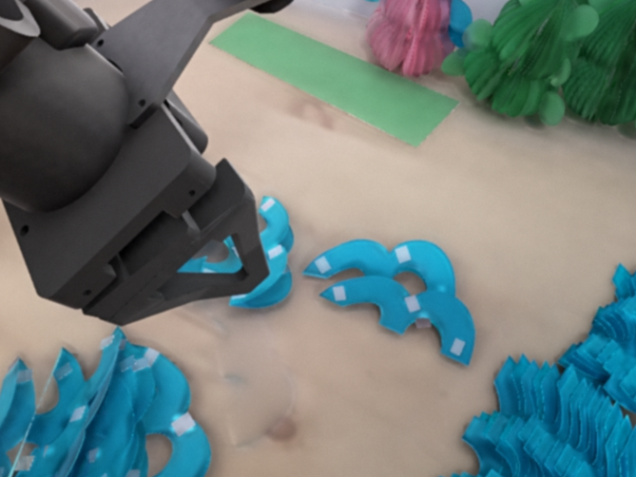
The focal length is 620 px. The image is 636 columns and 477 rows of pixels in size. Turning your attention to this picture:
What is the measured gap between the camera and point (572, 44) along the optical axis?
444 millimetres

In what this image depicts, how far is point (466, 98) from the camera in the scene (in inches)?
20.38

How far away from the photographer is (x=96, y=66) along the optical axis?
18.9 centimetres

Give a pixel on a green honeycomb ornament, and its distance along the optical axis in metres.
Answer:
[523,91], 0.478 metres

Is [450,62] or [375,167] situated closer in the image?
[375,167]

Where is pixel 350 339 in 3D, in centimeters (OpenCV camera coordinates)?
(1.9, 6.0, 37.1)

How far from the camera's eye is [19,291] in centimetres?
38.8

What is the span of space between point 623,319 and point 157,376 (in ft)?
0.897

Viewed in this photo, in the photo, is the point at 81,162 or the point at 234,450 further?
the point at 234,450

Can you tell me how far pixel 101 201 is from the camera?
190mm

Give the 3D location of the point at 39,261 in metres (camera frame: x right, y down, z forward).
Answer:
(-0.087, 0.007, 0.192)

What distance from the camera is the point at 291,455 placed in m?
0.326

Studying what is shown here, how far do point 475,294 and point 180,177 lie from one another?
260 millimetres

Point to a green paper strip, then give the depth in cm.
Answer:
(279, 49), 55.4 cm

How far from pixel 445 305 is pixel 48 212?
23.3 centimetres

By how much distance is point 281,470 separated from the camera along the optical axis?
321mm

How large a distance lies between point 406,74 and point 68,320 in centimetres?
33.7

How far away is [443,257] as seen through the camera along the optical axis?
0.391m

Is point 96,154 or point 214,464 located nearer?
point 96,154
